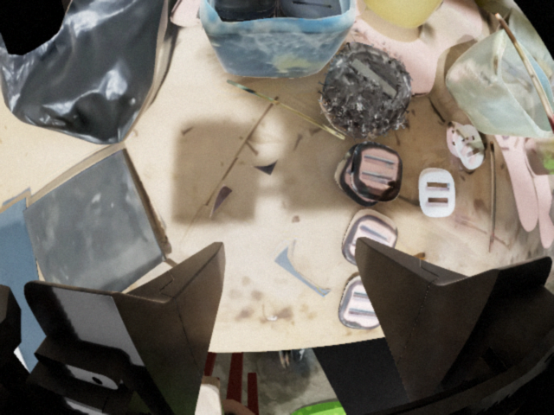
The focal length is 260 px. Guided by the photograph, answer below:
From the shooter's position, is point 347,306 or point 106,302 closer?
point 106,302

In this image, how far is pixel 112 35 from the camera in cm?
13.8

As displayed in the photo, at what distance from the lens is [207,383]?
0.512ft

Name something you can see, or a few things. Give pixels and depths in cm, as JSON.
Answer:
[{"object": "black square slab", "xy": [102, 235], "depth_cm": 16.6}, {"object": "blue tub", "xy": [267, 47], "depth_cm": 14.9}]

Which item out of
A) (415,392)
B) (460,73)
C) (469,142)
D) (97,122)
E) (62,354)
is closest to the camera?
(62,354)

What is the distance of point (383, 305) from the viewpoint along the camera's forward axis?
0.09 m

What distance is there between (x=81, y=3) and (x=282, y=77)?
174 mm

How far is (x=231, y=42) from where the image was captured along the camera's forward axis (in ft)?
0.45

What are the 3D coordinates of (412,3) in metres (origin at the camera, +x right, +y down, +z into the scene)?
(0.130, -0.195, 0.174)

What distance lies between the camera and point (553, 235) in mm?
230

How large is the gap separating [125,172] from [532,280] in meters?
0.23

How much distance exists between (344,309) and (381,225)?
71 mm

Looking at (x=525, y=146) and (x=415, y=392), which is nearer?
(x=415, y=392)

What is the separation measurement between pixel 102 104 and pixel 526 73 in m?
0.42

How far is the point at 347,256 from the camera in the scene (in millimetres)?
191

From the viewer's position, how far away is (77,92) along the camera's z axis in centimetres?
14.3

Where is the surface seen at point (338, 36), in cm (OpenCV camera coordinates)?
(3.9, -10.9, 14.0)

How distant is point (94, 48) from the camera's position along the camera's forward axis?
0.14 m
